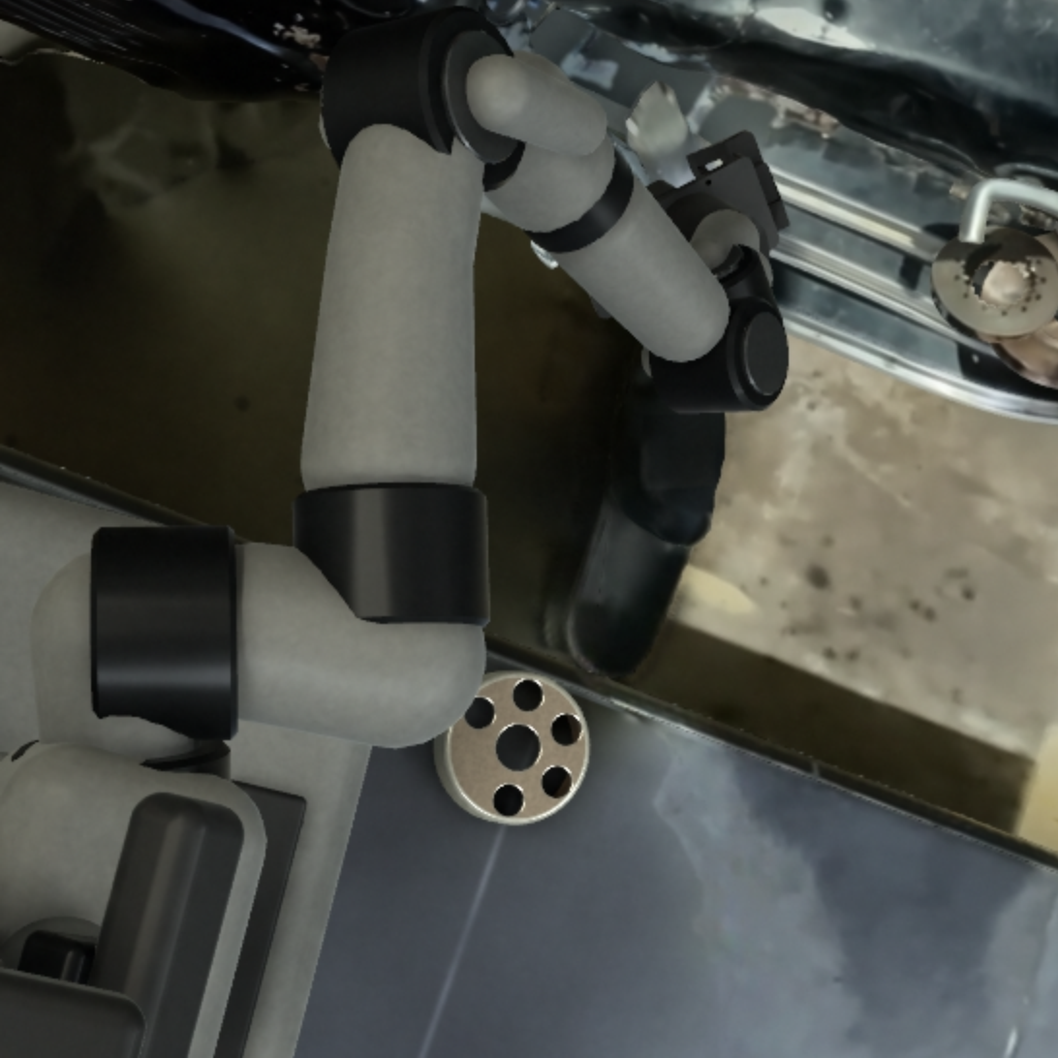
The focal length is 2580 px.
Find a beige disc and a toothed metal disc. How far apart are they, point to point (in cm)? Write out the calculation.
Beige disc: at (462, 746), depth ≈ 174.0 cm
Toothed metal disc: at (956, 264), depth ≈ 179.7 cm
Offset in the image plane ≈ 47.4 cm
Depth offset = 179.7 - 174.0 = 5.7 cm
Total distance = √(offset in the image plane² + depth offset²) = √(47.4² + 5.7²) = 47.7 cm
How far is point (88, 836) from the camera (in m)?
1.079
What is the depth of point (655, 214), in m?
1.344
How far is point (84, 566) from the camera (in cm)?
112.4
